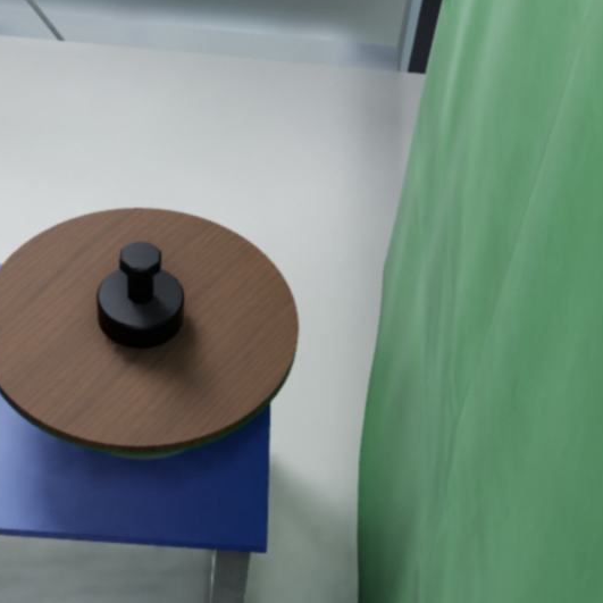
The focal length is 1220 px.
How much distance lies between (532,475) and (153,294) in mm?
251

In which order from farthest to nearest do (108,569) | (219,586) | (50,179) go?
(50,179) → (108,569) → (219,586)

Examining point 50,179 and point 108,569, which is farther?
point 50,179

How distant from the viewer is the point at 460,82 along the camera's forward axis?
621 millimetres

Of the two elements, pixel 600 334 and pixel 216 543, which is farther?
pixel 216 543

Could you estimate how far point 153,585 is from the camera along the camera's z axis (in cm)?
69.3

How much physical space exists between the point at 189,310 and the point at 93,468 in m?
0.09

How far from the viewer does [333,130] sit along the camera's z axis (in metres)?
0.99

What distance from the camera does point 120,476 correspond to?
1.963ft

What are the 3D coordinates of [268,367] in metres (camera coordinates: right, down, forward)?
(-0.016, 0.031, 0.579)

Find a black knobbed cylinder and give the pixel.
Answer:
(142, 294)

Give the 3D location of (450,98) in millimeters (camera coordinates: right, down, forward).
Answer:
(76, -105, 648)

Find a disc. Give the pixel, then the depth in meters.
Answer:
[34, 324], 0.583 meters

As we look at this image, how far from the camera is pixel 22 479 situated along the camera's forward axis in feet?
1.94

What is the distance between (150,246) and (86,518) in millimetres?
135

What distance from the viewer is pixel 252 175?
941 mm

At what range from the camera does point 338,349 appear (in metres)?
0.83

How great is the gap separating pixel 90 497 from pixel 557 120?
301mm

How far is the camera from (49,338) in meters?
0.58
